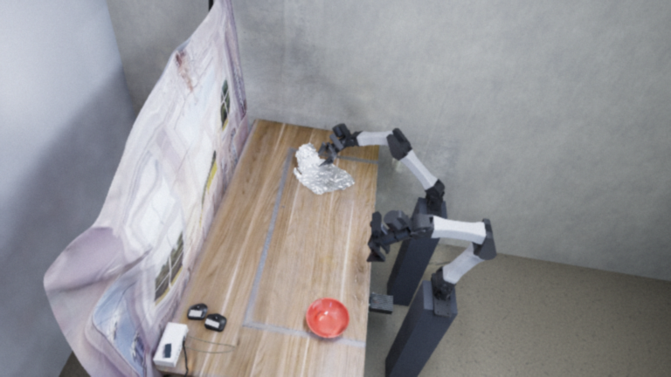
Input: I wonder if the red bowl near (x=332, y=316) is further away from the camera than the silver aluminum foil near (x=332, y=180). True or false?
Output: False
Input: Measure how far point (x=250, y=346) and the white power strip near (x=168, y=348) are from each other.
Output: Just about 0.28 meters.
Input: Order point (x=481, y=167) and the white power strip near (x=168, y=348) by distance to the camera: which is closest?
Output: The white power strip near (x=168, y=348) is in front.
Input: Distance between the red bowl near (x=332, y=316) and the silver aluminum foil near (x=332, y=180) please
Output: That's roughly 0.76 meters.
